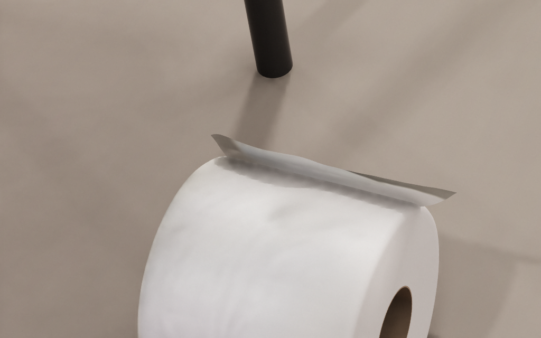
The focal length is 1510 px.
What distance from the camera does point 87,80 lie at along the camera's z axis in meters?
0.92

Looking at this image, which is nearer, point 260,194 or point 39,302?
point 260,194

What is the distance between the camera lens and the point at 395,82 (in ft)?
2.90

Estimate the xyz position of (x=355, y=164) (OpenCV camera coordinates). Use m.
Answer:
(0.048, -0.002, 0.840)

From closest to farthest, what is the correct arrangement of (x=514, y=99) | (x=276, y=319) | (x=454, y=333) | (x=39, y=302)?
(x=276, y=319) < (x=454, y=333) < (x=39, y=302) < (x=514, y=99)

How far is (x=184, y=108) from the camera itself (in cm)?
89.2

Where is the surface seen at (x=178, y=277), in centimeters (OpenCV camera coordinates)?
(-4.1, 4.8, 66.6)

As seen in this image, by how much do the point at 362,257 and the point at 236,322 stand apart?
0.06m

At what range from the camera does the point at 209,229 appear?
26.30 inches

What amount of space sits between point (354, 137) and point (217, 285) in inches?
8.68

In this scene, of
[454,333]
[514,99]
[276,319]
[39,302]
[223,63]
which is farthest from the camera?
[223,63]

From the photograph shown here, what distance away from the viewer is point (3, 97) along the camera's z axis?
92.0cm

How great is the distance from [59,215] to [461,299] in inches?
9.14

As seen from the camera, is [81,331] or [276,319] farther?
[81,331]

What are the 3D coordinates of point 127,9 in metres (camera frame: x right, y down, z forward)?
(-0.091, -0.102, 0.964)

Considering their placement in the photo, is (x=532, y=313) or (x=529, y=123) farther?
(x=529, y=123)

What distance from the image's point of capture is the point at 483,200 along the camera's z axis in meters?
0.81

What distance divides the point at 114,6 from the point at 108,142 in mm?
126

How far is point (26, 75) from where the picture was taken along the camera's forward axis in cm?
93.2

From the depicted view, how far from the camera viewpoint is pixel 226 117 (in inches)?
34.69

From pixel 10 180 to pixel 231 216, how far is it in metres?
0.24

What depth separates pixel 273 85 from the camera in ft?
2.94

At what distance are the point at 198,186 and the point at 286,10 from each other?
28.2cm
